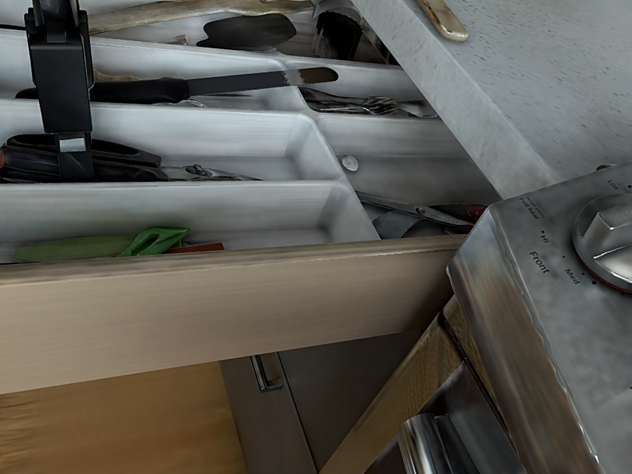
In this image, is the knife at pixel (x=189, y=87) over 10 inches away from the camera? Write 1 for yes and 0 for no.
1

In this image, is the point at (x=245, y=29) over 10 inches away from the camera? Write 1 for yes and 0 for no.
1

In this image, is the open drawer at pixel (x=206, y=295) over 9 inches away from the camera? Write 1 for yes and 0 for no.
1

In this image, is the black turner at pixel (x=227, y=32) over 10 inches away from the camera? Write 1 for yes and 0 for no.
1

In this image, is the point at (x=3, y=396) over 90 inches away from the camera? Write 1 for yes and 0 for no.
0

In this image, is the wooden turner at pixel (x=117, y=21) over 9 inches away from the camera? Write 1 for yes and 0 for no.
1

